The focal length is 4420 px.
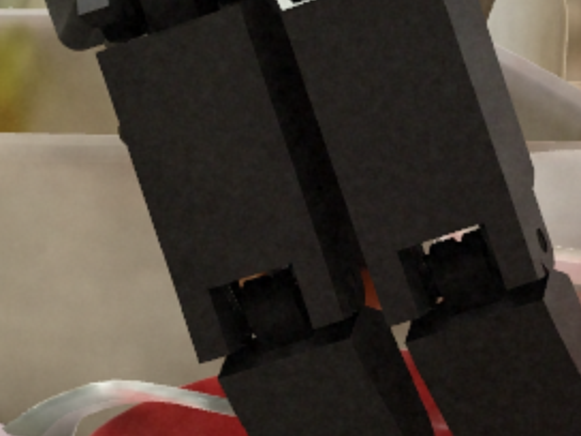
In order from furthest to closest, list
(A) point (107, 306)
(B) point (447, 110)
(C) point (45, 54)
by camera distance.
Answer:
(C) point (45, 54)
(A) point (107, 306)
(B) point (447, 110)

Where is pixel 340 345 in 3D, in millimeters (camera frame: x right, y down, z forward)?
(8, 19, 676)

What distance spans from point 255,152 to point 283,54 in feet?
0.06

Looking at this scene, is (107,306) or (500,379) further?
(107,306)

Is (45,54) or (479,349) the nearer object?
(479,349)

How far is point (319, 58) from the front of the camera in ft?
2.19

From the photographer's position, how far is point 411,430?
2.259 feet

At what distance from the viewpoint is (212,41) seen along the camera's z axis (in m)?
0.67

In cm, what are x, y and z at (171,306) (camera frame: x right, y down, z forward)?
(-2.3, 1.7, 84.9)

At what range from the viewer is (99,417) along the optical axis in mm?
849

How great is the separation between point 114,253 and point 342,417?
0.17m

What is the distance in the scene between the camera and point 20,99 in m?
1.07

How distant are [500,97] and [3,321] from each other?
0.20 meters

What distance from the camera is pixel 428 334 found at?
67.0cm

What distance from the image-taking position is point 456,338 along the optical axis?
0.67 meters

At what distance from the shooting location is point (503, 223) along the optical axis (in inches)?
26.04

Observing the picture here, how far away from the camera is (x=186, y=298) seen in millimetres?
680

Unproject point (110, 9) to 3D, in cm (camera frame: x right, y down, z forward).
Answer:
(-2.8, -3.2, 67.7)

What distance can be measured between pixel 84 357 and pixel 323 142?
171 millimetres

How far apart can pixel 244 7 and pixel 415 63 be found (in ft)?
0.10

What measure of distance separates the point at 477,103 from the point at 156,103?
0.05m

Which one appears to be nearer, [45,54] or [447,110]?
[447,110]

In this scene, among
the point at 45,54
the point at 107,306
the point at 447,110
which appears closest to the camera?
the point at 447,110
